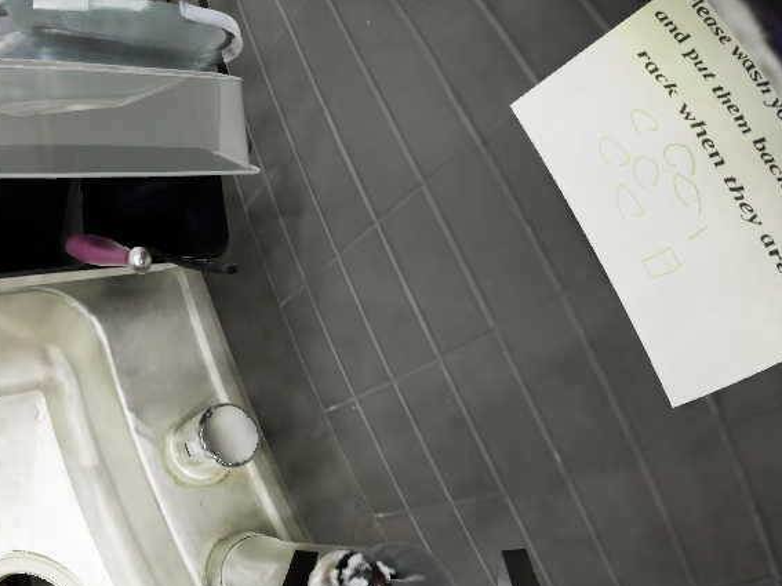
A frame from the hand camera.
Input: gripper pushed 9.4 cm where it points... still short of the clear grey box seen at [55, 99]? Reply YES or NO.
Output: NO
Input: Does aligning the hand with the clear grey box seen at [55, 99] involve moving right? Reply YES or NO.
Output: NO
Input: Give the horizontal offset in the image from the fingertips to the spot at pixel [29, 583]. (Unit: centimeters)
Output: 34.4 cm left, more or less.
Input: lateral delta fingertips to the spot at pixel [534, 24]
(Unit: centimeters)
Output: Roughly 6.7 cm right for the spot at pixel [534, 24].
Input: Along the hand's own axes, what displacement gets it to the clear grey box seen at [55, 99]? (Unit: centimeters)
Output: Measured from the fingertips in the gripper's frame, the clear grey box seen at [55, 99] lies 15.8 cm left, 15.9 cm up and 5.2 cm forward.
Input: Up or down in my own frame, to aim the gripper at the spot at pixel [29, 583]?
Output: In gripper coordinates, pointing straight at the spot at pixel [29, 583] requires the gripper to move down.
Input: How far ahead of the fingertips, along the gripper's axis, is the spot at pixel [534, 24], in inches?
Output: 4.7 in ahead.
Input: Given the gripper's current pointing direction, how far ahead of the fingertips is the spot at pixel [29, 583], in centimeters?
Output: 15.7 cm or so.
